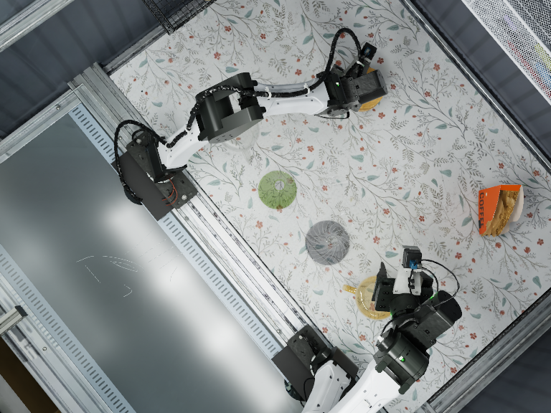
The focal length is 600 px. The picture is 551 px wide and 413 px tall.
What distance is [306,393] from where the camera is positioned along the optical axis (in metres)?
1.417

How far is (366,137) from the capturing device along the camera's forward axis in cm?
150.3

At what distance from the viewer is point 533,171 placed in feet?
4.978

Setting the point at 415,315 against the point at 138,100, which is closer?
the point at 415,315

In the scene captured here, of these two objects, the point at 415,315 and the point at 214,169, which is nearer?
the point at 415,315

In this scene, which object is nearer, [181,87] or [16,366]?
[181,87]

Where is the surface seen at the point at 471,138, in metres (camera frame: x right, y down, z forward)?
(0.498, -0.174, 1.518)

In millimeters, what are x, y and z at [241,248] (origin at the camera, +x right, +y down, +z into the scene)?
(-83, 103, 1464)

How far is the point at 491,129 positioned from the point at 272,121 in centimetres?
55.6

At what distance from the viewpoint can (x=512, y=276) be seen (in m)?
1.484

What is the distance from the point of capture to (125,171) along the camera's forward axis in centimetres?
145.0

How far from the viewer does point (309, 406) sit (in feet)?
3.791

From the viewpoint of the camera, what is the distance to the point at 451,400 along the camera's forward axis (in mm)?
1460

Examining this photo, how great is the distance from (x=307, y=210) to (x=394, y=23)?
537 millimetres

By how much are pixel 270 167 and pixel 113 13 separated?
50.5cm

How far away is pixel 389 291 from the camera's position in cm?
112.6

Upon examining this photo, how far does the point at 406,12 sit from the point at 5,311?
1.236m
